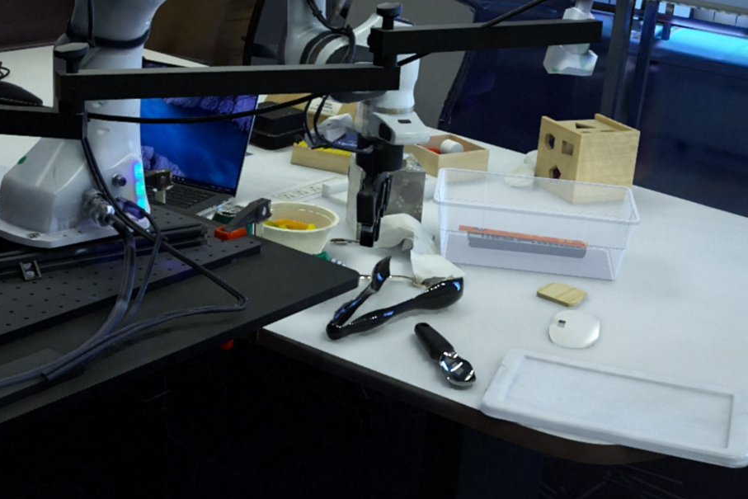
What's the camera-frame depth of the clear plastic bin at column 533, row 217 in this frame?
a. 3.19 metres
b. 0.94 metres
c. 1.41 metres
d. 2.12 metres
d
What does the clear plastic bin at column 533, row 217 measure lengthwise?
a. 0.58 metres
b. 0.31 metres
b
